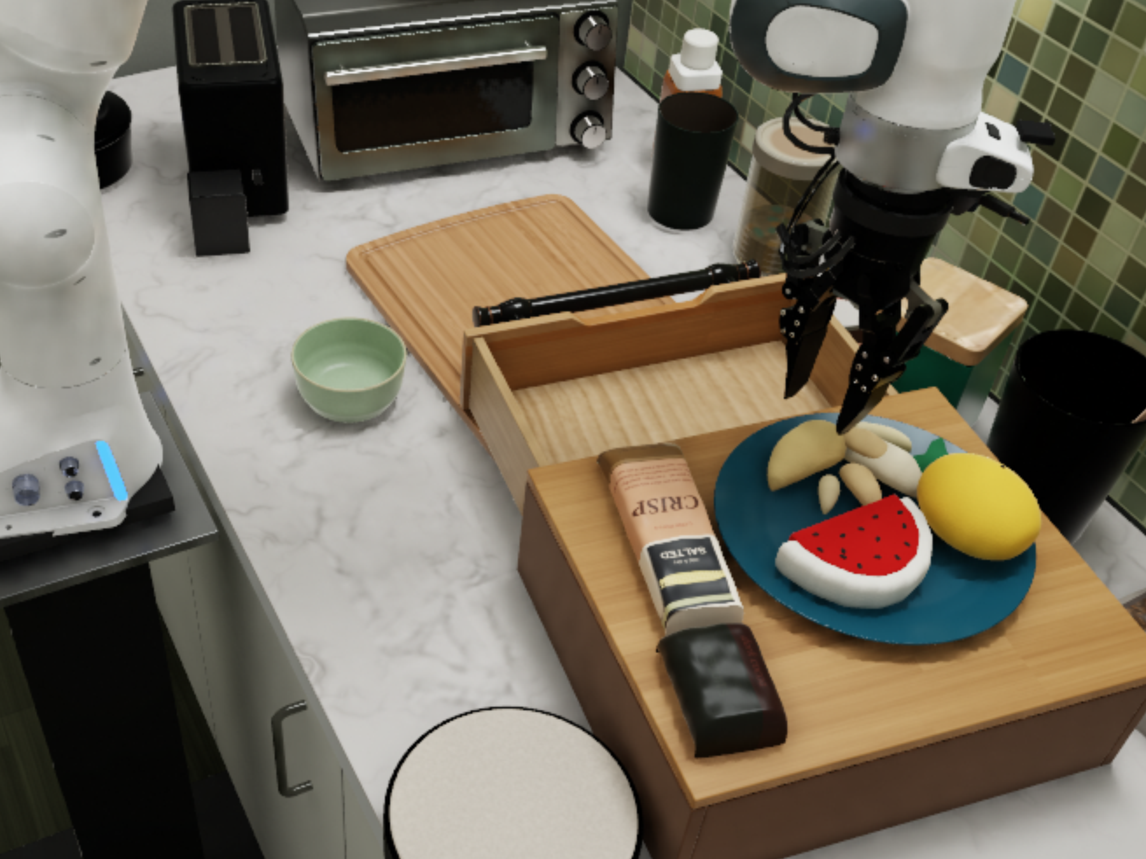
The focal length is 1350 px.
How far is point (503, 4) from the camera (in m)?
1.603
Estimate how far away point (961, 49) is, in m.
0.865
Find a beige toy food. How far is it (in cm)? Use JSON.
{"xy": [795, 459], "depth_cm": 111.2}
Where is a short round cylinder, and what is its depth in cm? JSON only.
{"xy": [504, 830], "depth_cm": 98.8}
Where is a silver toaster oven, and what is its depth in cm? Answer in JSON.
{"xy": [482, 55], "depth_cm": 158.0}
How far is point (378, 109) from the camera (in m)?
1.607
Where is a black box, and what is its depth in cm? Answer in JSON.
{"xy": [217, 224], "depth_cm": 152.1}
